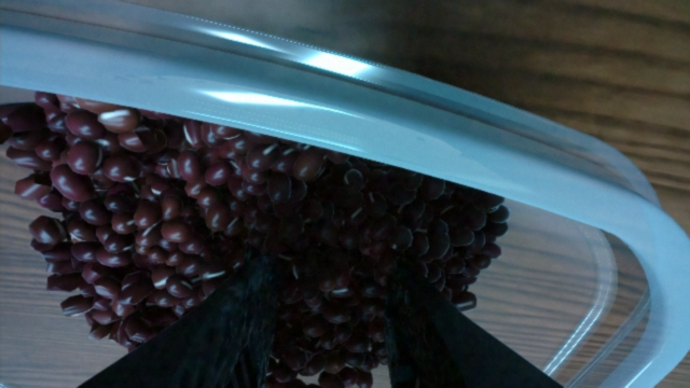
How far does the camera sit from the spot at (460,300), in cm? Digits only.
10.2
How far does the camera sit from the spot at (311,188), in cm? Digits only.
9.2
How far does the camera sit from the spot at (458,237), in cm? Digits only.
9.2
How far does the camera sit from the spot at (585,68), in cm? Digits only.
10.4
How far does the camera sit from the spot at (467,15), in cm? Digits only.
9.6
How far does the camera sit from the spot at (425,235), in cm? Digits only.
9.3
